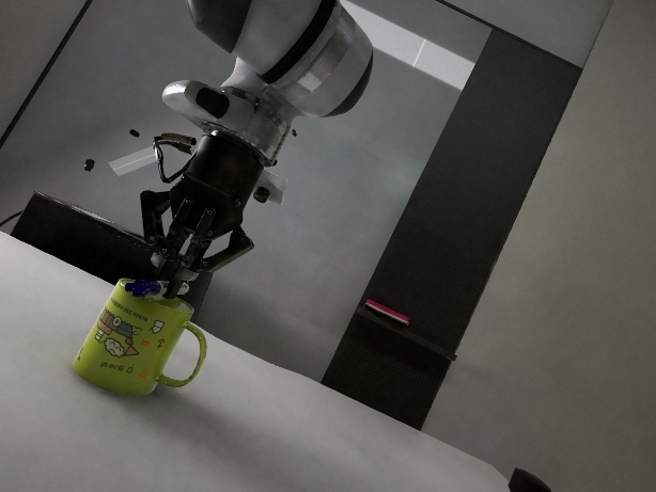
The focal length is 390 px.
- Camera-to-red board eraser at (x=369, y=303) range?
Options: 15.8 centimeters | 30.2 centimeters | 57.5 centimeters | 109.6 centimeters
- 109.6 centimeters
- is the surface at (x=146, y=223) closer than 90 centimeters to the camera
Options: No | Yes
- Yes
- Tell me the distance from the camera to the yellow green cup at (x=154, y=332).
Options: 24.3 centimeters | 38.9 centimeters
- 38.9 centimeters
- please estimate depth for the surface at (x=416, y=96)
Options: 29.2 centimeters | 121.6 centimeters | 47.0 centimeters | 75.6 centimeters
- 121.6 centimeters
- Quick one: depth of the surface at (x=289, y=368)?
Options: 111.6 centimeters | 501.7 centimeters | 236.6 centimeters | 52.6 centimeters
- 111.6 centimeters
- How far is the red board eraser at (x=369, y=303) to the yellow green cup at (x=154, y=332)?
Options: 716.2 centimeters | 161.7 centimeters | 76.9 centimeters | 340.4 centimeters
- 76.9 centimeters
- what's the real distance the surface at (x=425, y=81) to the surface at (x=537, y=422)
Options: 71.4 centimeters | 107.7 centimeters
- 107.7 centimeters
